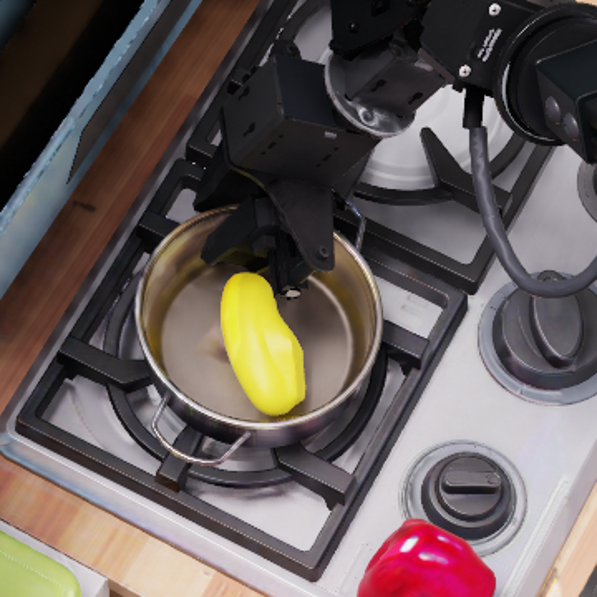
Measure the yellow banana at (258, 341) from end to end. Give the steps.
Physical size ≈ 5.7 cm
Edge pixels: (228, 280), (291, 407)
Size in pixels = √((291 - 228)² + (407 - 280)²) = 142 px
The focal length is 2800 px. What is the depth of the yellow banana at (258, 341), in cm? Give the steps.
Distance = focal length × physical size / size in pixels = 2800 × 5.7 / 142 = 112.4 cm
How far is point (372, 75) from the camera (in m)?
0.992
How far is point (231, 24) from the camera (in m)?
1.196
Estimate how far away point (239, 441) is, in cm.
104.8
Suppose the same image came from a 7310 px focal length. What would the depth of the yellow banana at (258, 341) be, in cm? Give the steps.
Distance = focal length × physical size / size in pixels = 7310 × 5.7 / 142 = 293.4 cm
